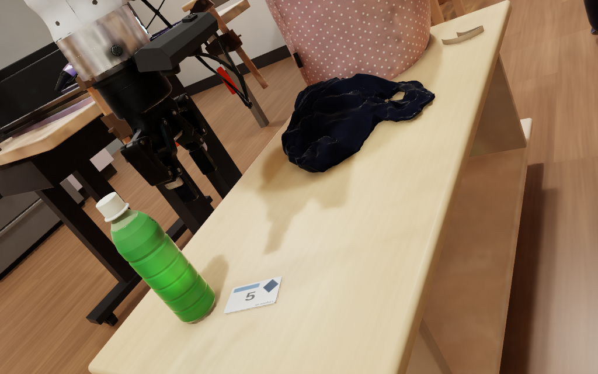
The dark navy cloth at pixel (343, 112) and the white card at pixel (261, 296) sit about 0.437 meters from each other.
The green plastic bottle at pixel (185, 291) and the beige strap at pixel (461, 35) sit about 0.820 meters from each other.
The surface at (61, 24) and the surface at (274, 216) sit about 0.440 meters from each other.
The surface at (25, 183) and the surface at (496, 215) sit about 1.294 meters from each other.
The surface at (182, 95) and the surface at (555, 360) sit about 0.779 meters from each other.
